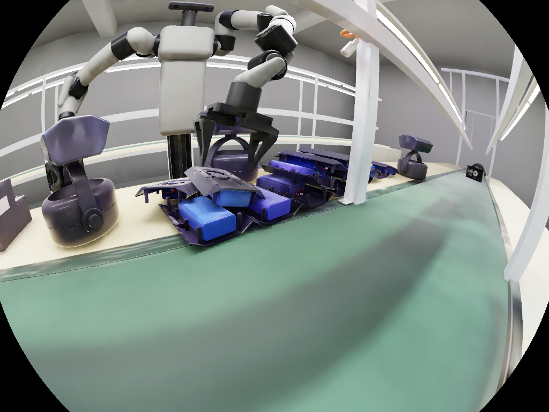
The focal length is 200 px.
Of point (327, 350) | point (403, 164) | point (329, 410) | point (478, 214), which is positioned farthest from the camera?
point (403, 164)

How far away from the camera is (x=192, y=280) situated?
7.68 inches

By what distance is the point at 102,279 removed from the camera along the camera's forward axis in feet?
0.541

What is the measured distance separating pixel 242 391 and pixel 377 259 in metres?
0.223

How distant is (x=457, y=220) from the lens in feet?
1.179

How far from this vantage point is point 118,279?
0.172m

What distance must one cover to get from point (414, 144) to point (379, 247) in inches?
27.56

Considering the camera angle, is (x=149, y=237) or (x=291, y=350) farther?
(x=149, y=237)

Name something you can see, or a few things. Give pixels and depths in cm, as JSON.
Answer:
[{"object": "dark rectangular cover", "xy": [222, 191], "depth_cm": 29.1}, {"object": "finished fan", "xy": [417, 172], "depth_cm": 73.3}, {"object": "dark rectangular casing", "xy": [186, 187], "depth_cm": 30.7}]

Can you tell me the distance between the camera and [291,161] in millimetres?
522

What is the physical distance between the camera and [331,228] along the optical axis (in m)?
0.319

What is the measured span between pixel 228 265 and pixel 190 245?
0.232ft

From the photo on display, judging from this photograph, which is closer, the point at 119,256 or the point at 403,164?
the point at 119,256

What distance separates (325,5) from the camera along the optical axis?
0.621 ft

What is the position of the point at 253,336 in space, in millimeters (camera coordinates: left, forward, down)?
(17, 140, 107)

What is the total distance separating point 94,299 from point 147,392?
12.5 centimetres

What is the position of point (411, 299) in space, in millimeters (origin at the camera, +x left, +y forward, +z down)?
(-151, 168, 103)

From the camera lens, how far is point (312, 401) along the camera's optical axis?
8.7cm
